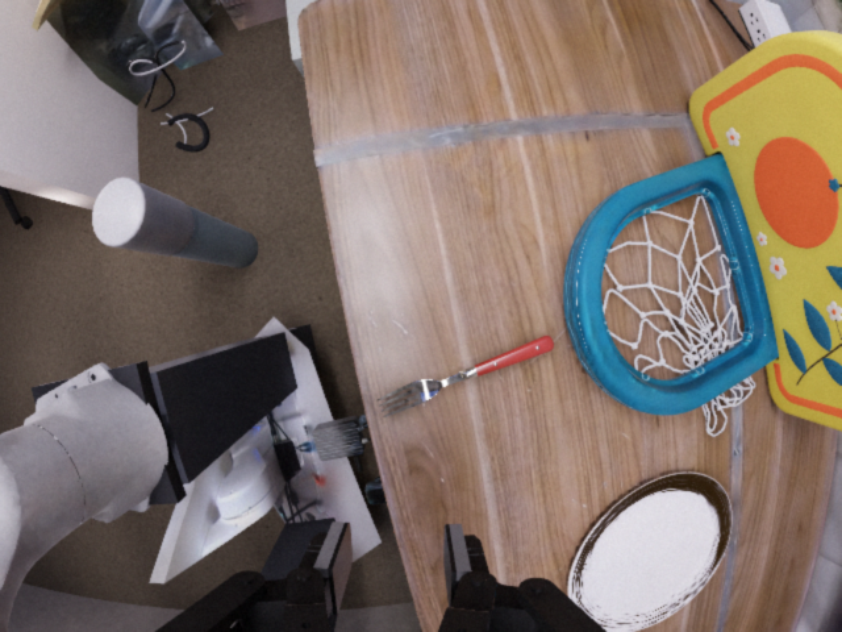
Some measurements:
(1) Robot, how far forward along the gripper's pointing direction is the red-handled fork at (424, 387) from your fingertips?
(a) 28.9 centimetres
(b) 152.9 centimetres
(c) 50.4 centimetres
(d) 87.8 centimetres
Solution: a
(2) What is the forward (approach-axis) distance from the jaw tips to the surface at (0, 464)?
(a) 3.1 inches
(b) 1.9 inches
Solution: b
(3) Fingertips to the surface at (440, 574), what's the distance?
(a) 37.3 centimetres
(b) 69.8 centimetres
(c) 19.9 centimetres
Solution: a
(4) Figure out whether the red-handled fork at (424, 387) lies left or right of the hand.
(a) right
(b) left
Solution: a
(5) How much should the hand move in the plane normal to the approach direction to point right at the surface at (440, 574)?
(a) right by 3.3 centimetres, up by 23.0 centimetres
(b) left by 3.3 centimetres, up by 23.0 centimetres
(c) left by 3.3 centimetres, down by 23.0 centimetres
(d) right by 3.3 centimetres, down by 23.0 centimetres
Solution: d
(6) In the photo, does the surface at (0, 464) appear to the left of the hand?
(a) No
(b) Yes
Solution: b
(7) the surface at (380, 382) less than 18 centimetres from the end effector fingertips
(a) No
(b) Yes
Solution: a
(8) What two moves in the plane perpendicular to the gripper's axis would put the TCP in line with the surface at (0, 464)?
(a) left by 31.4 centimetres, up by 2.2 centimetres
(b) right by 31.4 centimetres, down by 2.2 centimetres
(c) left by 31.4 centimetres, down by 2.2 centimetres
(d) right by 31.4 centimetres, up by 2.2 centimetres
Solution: c
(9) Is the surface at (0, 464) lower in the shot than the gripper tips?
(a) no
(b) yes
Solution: a
